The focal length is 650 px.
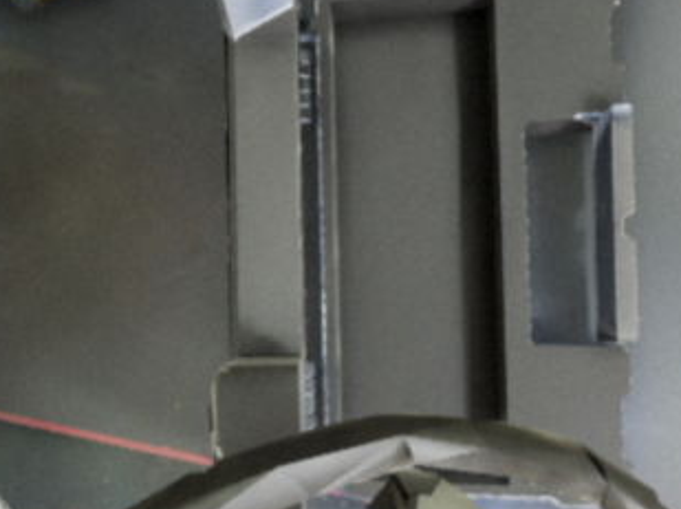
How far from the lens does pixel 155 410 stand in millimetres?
418

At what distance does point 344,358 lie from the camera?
409 millimetres

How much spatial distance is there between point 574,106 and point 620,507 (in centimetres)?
35.3

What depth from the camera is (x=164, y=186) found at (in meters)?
0.434

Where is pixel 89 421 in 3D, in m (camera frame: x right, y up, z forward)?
(-0.171, -0.114, 0.420)

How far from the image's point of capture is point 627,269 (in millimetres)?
364

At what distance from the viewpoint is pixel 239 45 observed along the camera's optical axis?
26.6cm

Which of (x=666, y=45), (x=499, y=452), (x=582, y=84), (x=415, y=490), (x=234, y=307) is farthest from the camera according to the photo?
(x=666, y=45)

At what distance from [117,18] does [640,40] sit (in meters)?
0.338

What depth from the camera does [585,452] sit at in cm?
7.2

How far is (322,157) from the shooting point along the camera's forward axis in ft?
1.302

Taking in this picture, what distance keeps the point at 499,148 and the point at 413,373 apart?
0.144 m

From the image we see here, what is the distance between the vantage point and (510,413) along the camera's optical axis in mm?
374

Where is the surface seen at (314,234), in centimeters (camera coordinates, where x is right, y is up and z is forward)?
(-1.8, 1.2, 42.4)

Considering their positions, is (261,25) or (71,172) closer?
(261,25)

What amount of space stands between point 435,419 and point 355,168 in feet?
1.193

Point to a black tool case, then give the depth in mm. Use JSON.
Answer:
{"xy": [446, 128], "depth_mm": 420}

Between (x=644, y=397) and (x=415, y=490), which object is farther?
(x=644, y=397)
